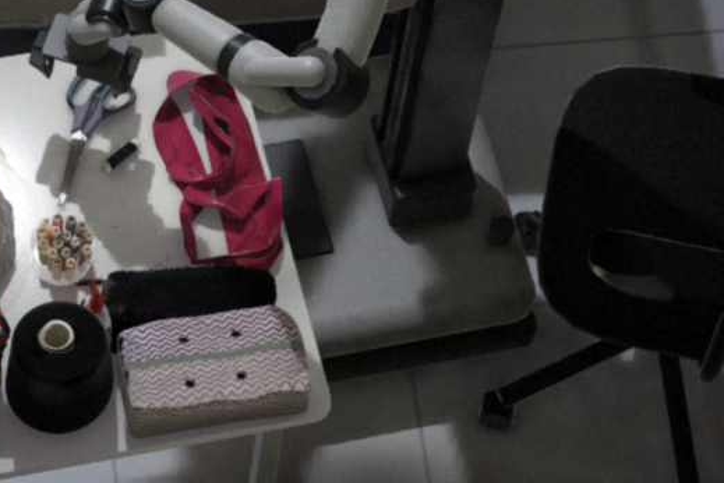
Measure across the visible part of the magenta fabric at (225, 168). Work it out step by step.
Actual size: about 12.1 cm
Edge pixels: (174, 184), (260, 159)
Apparent size = sqrt((260 - 174)^2 + (184 - 159)^2) = 90 px
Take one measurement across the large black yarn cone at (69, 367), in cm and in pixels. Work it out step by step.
Actual size: about 13.2 cm
Edge pixels: (6, 367), (112, 367)
Apparent size = 112 - 6 = 106 px
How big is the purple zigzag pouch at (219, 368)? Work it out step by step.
Actual size: about 23.8 cm
Edge pixels: (120, 384), (306, 355)
Apparent size = sqrt((306 - 120)^2 + (384 - 355)^2) = 188 px
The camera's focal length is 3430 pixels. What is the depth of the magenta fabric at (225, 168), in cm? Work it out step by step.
Distance from the camera = focal length * actual size / apparent size = 3430 * 12.1 / 90 = 461.1 cm
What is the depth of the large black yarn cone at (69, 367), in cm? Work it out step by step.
Distance from the camera = focal length * actual size / apparent size = 3430 * 13.2 / 106 = 427.1 cm
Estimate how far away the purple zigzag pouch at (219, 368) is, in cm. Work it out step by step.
Distance from the camera = focal length * actual size / apparent size = 3430 * 23.8 / 188 = 434.2 cm
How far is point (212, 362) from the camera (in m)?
4.252
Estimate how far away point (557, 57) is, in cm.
552.7
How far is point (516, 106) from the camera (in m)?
5.478
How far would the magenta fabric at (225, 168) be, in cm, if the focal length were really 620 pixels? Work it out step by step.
Distance from the camera = focal length * actual size / apparent size = 620 * 12.1 / 90 = 83.4 cm
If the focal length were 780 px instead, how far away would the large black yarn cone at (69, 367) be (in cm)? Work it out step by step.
Distance from the camera = focal length * actual size / apparent size = 780 * 13.2 / 106 = 97.1 cm
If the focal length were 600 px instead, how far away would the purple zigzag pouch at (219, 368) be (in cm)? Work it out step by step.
Distance from the camera = focal length * actual size / apparent size = 600 * 23.8 / 188 = 76.0 cm
